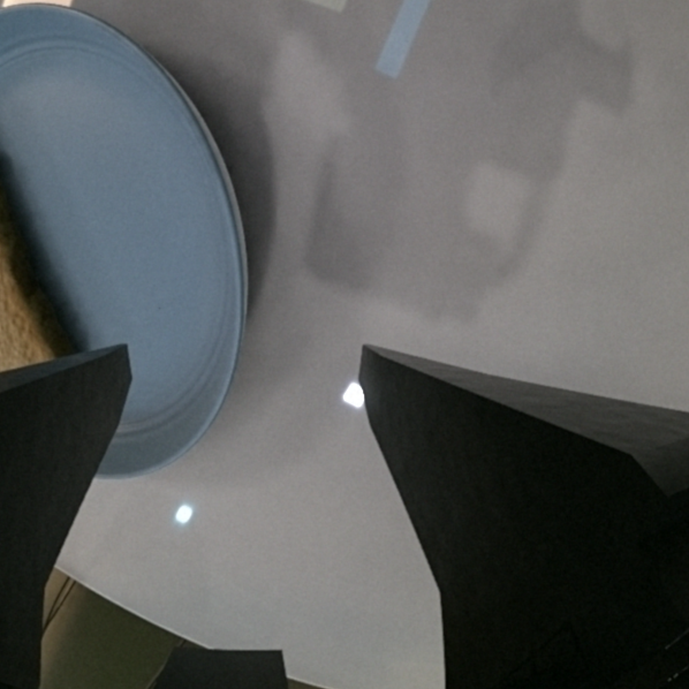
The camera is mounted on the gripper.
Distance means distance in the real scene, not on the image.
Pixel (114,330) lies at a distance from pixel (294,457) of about 9.9 cm.
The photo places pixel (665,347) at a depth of 15.2 cm.
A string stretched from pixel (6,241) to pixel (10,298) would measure 2.5 cm.
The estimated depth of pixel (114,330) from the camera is 17.1 cm.
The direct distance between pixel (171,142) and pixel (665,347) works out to 21.2 cm.
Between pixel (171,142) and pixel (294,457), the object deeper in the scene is pixel (294,457).
